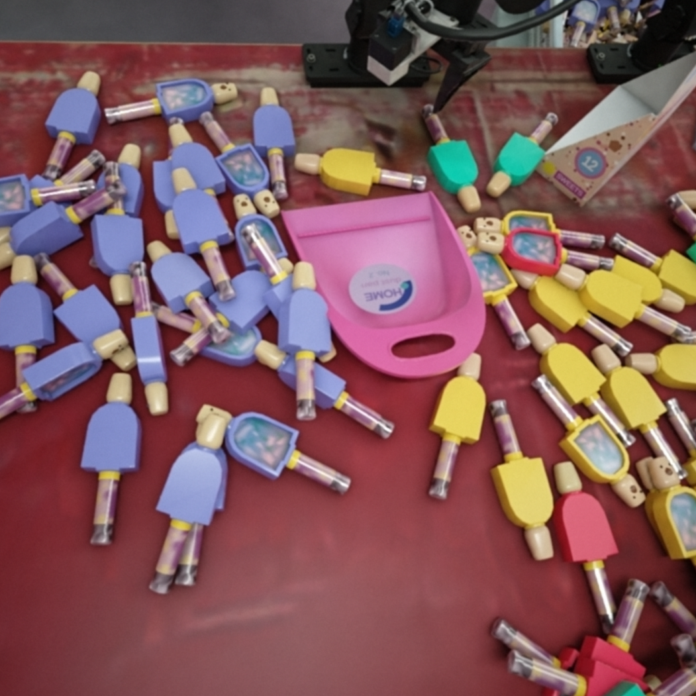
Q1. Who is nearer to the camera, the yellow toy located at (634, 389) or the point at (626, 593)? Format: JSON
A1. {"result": "point at (626, 593)"}

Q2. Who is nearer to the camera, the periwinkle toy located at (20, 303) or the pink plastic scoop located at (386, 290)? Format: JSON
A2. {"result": "periwinkle toy"}

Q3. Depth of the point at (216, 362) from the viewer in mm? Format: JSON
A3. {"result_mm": 763}

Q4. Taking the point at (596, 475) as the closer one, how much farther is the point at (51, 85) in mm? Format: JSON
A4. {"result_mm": 126}

